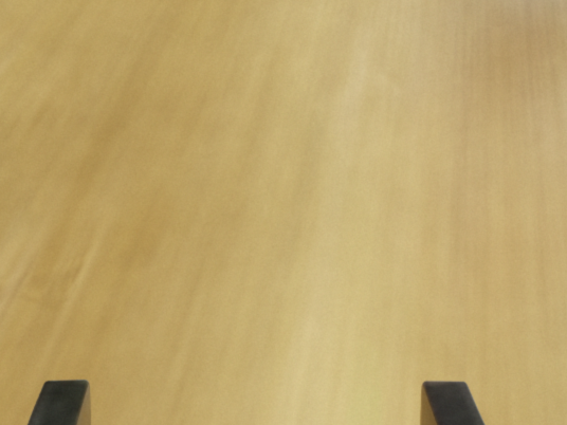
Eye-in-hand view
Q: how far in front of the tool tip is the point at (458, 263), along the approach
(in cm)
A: roughly 27.9 cm
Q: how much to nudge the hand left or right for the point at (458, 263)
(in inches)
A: right by 3.5 in
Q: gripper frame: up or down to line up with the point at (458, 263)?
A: down
